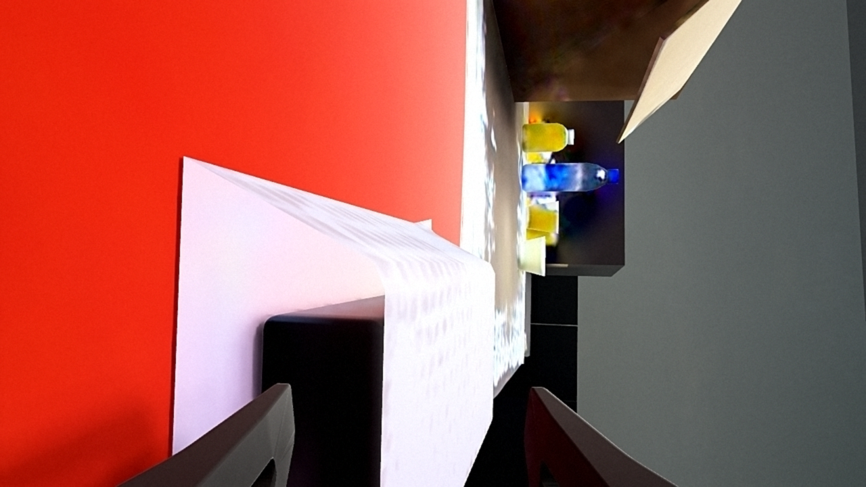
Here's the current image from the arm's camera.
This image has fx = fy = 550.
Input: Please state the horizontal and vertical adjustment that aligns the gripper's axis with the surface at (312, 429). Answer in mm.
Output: Left 26 millimeters, down 23 millimeters
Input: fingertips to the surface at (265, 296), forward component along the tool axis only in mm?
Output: 43 millimeters
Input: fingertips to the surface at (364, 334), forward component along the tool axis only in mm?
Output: 27 millimeters
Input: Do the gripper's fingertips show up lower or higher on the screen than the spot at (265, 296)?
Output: Lower
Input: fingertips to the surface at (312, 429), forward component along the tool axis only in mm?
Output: 19 millimeters
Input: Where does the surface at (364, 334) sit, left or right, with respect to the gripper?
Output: Left
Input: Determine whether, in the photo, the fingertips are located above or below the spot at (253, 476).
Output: Above
